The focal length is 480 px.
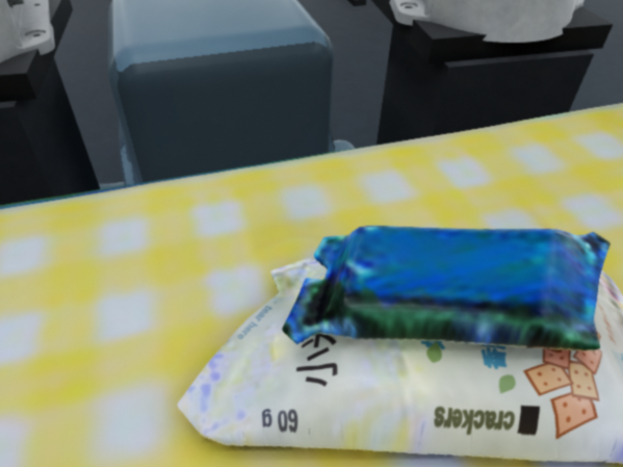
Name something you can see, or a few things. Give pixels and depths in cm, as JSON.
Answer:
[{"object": "blue small packet", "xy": [449, 291], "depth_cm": 16.6}]

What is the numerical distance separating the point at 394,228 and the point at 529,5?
329mm

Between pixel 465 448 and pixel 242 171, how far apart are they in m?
0.20

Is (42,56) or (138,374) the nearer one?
(138,374)

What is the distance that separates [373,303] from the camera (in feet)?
0.54

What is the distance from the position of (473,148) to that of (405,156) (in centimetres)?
4.9

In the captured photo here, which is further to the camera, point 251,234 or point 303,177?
point 303,177

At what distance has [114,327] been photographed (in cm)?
22.0

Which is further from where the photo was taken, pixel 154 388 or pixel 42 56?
pixel 42 56

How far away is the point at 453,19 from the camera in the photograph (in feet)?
1.41

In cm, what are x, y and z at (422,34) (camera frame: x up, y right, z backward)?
(17.7, 9.9, -43.3)

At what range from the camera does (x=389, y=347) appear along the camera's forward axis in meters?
0.18

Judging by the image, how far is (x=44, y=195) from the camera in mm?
425

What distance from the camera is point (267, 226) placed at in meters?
0.27

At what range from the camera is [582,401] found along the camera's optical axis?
168 mm

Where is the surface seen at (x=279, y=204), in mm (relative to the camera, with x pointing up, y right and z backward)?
(17, -19, -286)

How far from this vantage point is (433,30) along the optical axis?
1.407 ft

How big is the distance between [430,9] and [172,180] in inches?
11.52
